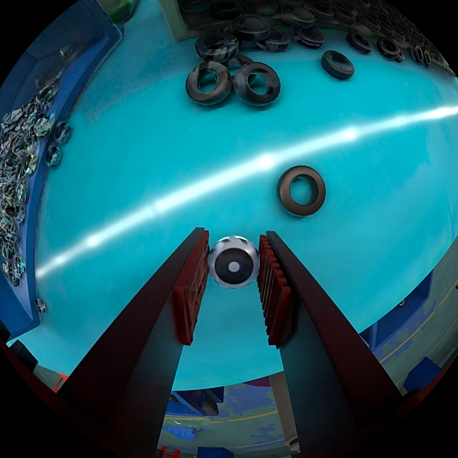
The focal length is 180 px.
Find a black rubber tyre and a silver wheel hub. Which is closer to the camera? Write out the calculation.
Black rubber tyre: pixel (317, 186), depth ≈ 11.6 cm
Silver wheel hub: pixel (235, 272), depth ≈ 7.0 cm
Compare the depths: 7.0 < 11.6
Closer: silver wheel hub
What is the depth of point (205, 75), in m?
0.11
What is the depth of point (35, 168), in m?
0.11
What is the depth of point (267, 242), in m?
0.07
